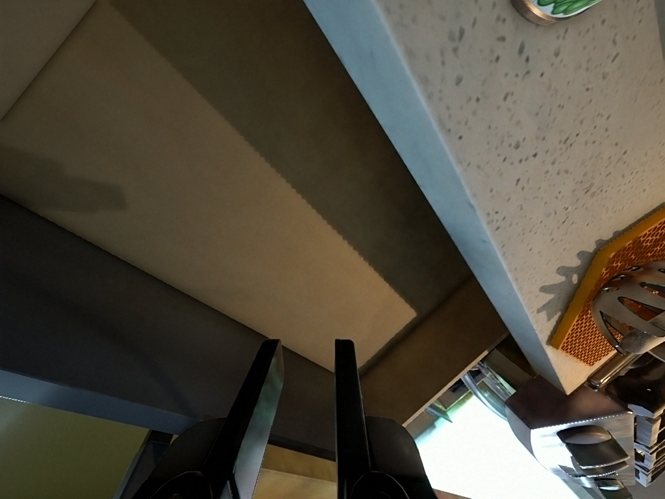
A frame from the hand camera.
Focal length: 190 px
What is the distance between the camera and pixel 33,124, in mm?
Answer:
~181 millimeters.
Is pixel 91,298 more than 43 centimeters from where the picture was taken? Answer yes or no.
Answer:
No.
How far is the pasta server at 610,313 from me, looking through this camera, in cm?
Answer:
~14.2 centimeters.
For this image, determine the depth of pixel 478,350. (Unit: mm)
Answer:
~320 millimeters.
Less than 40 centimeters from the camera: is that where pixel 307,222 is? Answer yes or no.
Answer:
Yes.
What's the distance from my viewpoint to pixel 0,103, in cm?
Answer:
~16.7 centimeters.
